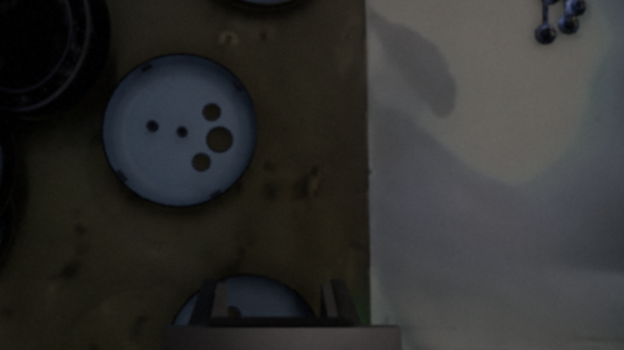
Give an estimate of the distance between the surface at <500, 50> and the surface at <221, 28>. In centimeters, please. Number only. 13.2
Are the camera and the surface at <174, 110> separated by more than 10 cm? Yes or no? yes
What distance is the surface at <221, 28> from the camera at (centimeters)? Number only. 23.4
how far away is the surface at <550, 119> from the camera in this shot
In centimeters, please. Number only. 25.7
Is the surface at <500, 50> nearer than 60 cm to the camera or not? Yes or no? yes
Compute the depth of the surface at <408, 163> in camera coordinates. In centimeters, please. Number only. 24.7
